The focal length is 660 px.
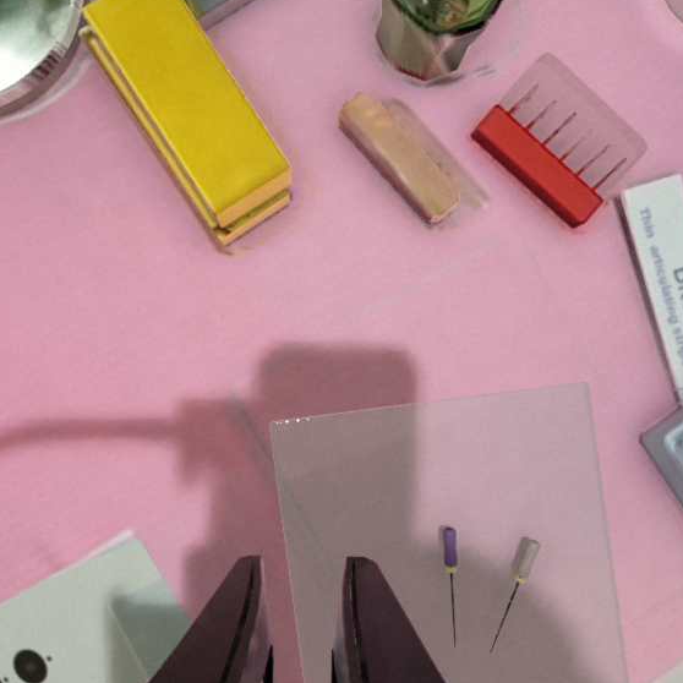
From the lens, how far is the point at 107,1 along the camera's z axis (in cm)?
16.1

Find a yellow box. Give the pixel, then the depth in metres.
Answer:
[143, 23], 0.162 metres

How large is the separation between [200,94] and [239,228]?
3.4cm

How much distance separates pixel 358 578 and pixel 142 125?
13.7cm

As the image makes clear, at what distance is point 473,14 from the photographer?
0.563ft

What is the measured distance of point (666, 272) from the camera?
192mm

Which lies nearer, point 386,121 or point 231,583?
point 231,583

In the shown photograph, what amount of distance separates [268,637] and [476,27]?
0.146 metres

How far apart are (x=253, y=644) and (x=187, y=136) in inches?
4.95

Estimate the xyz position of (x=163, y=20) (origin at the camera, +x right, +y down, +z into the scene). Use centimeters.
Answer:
(-4.4, -7.8, 16.2)

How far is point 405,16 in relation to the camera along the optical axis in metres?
0.162

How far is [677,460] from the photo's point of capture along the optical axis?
7.03 inches

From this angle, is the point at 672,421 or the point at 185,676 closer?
the point at 185,676

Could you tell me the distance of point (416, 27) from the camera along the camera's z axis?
163 millimetres

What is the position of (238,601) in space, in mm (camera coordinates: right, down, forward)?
(-13, 31, 78)

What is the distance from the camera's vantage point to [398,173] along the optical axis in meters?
0.182

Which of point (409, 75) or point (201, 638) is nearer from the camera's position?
point (201, 638)

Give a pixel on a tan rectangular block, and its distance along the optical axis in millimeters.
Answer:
(406, 167), 182 millimeters

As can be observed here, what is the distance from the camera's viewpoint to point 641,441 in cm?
19.0

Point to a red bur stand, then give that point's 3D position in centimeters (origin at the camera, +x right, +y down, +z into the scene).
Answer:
[575, 124], at (6.5, -6.0, 18.7)
